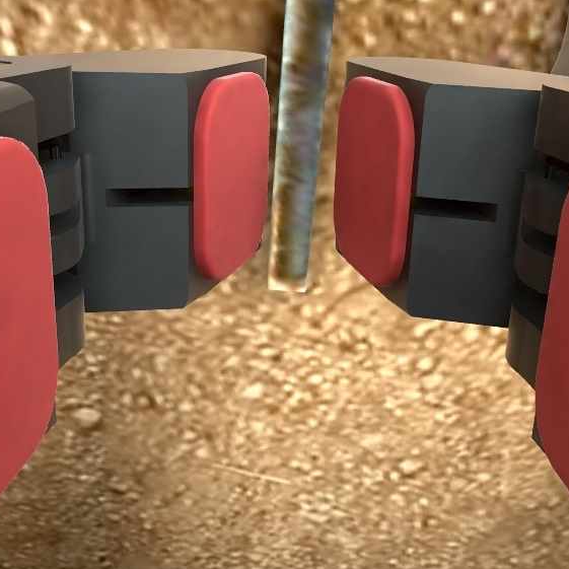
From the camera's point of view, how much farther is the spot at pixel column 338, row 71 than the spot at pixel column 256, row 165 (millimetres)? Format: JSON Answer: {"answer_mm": 55}
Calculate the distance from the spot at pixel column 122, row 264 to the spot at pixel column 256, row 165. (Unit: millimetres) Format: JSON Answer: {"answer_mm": 33}
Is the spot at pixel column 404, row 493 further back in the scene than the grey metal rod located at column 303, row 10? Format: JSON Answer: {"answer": true}
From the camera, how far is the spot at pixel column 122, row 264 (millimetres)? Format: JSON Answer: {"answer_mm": 124}
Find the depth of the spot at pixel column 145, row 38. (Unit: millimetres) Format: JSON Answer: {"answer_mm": 194}
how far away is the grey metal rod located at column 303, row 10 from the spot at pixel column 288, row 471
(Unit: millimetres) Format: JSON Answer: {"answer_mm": 169}
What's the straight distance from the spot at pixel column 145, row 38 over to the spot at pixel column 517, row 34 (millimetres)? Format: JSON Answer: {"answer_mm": 92}
